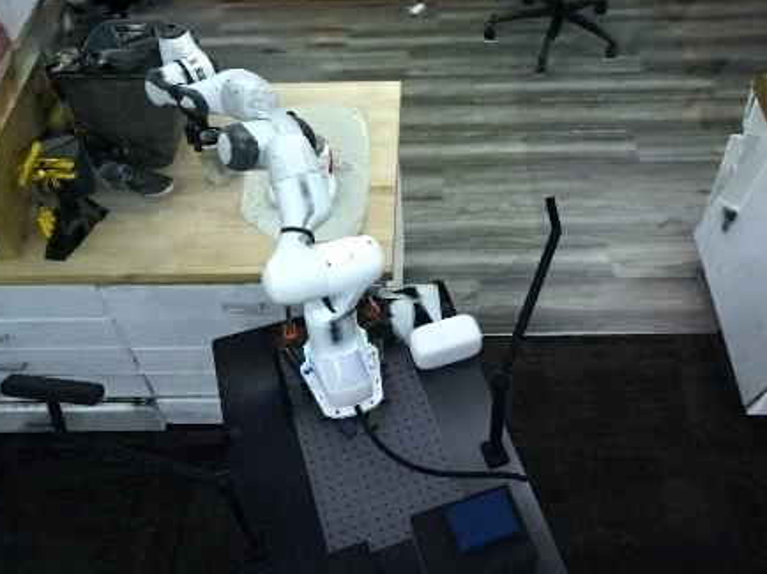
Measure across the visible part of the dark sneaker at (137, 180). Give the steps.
True size: about 21.2 cm
Opposite edges: (101, 170), (172, 190)
Size in pixels = sqrt((172 - 101)^2 + (190 - 170)^2) = 74 px
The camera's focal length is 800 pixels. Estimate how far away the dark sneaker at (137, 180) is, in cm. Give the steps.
Depth = focal length * true size / size in pixels = 800 * 21.2 / 74 = 229.2 cm
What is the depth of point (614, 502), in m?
2.563
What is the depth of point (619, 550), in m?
2.463
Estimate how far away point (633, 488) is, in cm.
259.3
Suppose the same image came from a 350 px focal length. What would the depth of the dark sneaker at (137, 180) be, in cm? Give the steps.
Depth = focal length * true size / size in pixels = 350 * 21.2 / 74 = 100.3 cm
